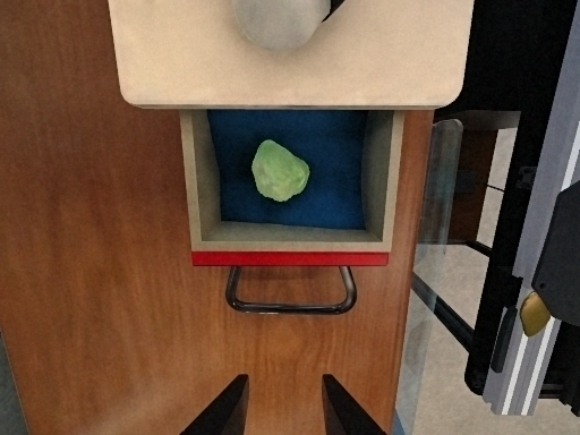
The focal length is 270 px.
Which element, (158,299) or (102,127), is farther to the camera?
(158,299)

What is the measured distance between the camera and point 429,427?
3.700ft

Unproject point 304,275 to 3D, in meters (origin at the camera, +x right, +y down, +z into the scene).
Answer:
(0.013, 0.054, 0.248)

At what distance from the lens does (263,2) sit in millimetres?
80

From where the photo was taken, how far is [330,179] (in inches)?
7.24

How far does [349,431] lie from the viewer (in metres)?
0.075

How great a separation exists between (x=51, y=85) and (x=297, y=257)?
237 mm

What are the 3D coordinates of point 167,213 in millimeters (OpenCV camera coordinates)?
(-108, -3, 234)

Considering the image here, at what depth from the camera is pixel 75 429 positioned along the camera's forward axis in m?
0.291

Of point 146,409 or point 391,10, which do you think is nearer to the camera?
point 391,10

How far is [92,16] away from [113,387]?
13.33 inches

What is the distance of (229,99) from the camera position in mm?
118

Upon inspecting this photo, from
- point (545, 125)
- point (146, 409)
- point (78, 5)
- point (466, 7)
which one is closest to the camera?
point (466, 7)

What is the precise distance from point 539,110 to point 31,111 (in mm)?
428

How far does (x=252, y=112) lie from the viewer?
0.537 ft

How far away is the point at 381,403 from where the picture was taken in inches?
11.09

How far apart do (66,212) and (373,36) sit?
0.271 metres

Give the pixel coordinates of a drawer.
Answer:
(272, 241)
